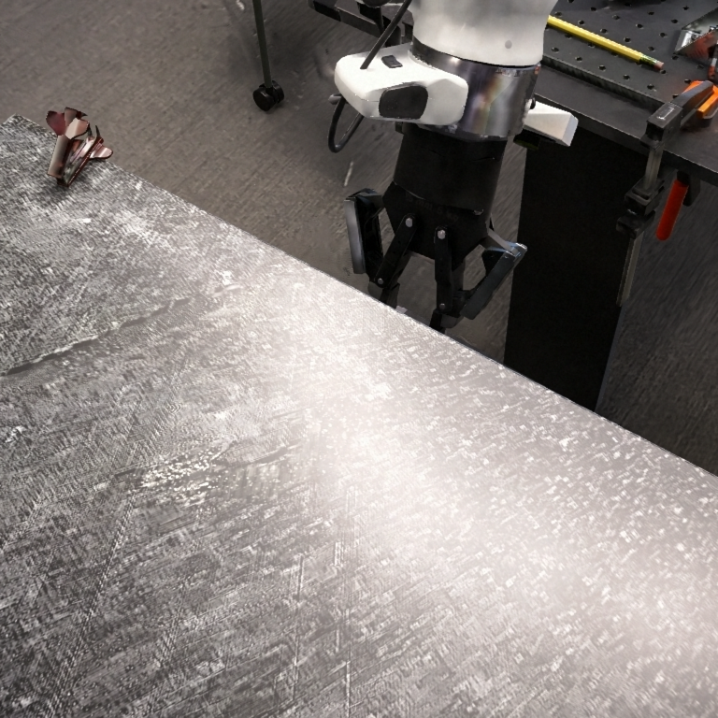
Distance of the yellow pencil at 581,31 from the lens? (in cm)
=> 98.3 centimeters
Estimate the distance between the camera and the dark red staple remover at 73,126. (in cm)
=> 75.1 centimeters
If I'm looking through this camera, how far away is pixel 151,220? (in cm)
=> 74.7 centimeters
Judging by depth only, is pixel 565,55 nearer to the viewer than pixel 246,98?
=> Yes
